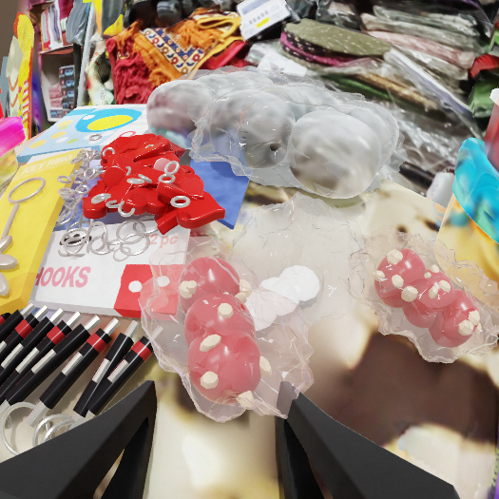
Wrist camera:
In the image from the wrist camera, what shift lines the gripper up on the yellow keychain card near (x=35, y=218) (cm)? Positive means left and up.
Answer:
[+11.5, +6.1]
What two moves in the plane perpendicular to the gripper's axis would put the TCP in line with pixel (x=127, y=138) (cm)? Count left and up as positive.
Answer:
[+7.7, +11.1]
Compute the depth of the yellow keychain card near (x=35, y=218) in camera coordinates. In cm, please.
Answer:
15.4
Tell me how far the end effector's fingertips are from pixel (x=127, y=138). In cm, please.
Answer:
20.7
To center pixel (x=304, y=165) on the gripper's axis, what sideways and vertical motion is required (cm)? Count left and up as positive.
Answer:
[-5.4, +8.5]
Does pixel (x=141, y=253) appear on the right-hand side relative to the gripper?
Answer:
No
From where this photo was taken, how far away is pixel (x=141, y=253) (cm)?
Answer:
15.5
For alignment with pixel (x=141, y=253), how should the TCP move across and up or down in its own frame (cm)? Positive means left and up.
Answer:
[+4.2, +3.8]
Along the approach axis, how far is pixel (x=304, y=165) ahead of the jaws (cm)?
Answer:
10.7
